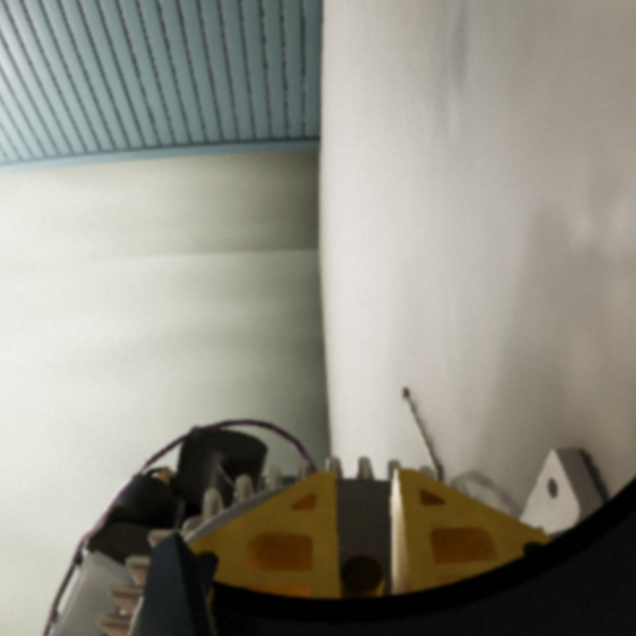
Q1. Taking 30 cm as the threshold, is pixel (542, 97) beyond it from the camera? Write 1 for yes and 0 for no.
A1. 0

Q2. Which is farther out, pixel (635, 54) or pixel (548, 22)?
A2. pixel (548, 22)

Q3. Need to know if pixel (473, 532) is further from the camera than pixel (404, 136). Write 1 for yes and 0 for no.
A3. 0

Q4. For pixel (388, 276) and pixel (544, 414), how much farther from the camera is the first in cm? Number only.
A4. 44.1

Q5. Judging from the image, how far is pixel (404, 136) from pixel (548, 22) in cm? Number only.
A5. 33.2

